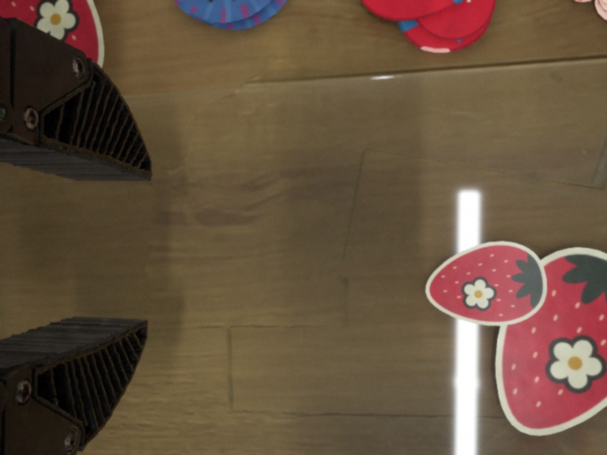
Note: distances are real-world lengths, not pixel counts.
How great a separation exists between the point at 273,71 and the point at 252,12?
24 millimetres

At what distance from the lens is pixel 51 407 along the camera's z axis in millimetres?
138

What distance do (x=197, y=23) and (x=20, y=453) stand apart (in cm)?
18.1

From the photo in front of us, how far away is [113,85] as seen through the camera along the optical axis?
16.6 centimetres

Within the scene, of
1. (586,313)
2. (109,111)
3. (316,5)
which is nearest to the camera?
(109,111)

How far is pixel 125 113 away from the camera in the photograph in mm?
175

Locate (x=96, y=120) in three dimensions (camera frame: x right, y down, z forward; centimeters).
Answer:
(-5.4, -2.8, 15.9)

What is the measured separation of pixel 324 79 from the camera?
0.242 meters

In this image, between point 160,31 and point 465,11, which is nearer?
point 465,11

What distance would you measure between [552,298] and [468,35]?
102 millimetres

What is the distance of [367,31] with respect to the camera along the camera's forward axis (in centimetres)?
24.0

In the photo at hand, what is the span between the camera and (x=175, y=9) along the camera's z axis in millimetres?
253

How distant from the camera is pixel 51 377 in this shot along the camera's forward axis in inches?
5.42

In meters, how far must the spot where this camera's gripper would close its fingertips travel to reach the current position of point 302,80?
0.102

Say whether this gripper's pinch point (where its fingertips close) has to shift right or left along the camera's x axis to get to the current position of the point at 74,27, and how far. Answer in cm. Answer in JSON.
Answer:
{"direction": "left", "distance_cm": 3.6}

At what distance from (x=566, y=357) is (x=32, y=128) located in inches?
7.44

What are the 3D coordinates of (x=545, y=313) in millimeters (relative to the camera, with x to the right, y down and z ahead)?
(88, 31, 220)

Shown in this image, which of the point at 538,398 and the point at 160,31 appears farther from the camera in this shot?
the point at 160,31

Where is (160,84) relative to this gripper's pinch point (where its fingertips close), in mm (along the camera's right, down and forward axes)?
(2, -66, 58)

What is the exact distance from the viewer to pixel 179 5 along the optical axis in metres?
0.249

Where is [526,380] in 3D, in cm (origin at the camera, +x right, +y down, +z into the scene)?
(8.1, 5.5, 22.1)

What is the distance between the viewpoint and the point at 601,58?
8.89 inches

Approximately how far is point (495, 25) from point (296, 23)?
7.7cm

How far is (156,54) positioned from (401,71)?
10.2 cm

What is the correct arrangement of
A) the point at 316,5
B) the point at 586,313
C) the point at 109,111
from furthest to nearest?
the point at 316,5 > the point at 586,313 > the point at 109,111

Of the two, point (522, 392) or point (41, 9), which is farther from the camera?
point (41, 9)

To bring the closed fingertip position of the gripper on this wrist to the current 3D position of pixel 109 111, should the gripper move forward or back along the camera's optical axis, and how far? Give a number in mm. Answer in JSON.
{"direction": "back", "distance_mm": 31}
